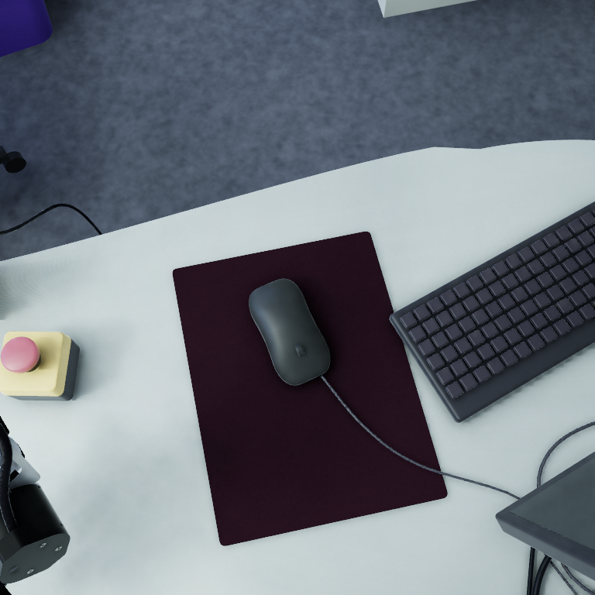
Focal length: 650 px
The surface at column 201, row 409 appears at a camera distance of 0.77 metres.
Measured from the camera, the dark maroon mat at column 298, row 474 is 0.74 metres away.
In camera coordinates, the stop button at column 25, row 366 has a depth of 0.70 metres.
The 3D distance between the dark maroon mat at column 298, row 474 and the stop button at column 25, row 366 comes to 0.32 metres.
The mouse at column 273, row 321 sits 0.76 metres from the camera.
